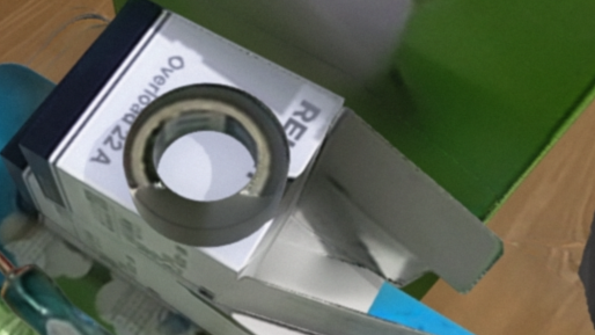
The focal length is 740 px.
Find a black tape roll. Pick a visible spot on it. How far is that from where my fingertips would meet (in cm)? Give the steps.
Where the fingertips would meet: at (252, 249), depth ≈ 10.0 cm
Black tape roll: at (177, 121), depth ≈ 25.1 cm
Forward = object depth − fingertip depth = 25.1 − 10.0 = 15.1 cm
Right of the fingertips ≈ -1.6 cm
Down from the fingertips ≈ -3.1 cm
Straight-line distance = √(forward² + right² + down²) = √(15.1² + (-1.6)² + (-3.1)²) = 15.5 cm
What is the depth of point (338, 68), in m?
0.322
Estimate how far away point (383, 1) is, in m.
0.272
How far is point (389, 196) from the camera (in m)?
0.266
